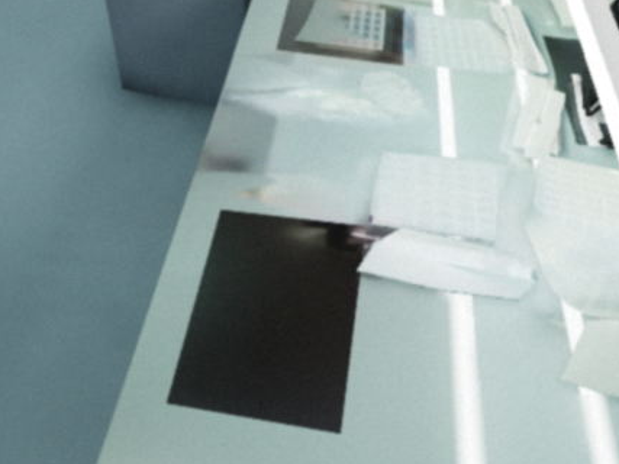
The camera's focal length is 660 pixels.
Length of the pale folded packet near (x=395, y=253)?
around 1.1 feet

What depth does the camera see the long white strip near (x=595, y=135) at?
around 5.3 feet

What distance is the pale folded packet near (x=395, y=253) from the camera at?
around 4.4 feet

